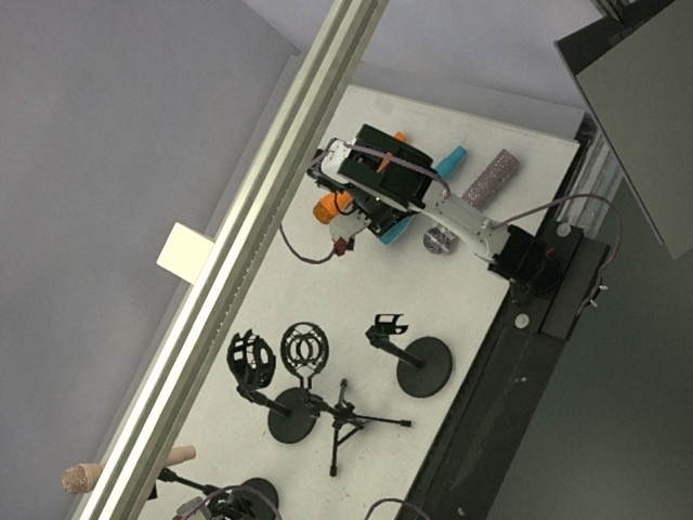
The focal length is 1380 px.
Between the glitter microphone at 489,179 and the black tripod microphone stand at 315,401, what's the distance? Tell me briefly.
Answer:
I'd say 0.52 m.
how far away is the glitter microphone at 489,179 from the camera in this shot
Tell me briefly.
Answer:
It's 2.52 m away.
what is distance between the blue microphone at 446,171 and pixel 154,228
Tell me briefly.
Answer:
It comes to 0.63 m.
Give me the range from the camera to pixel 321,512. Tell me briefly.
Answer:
2.50 m from the camera.
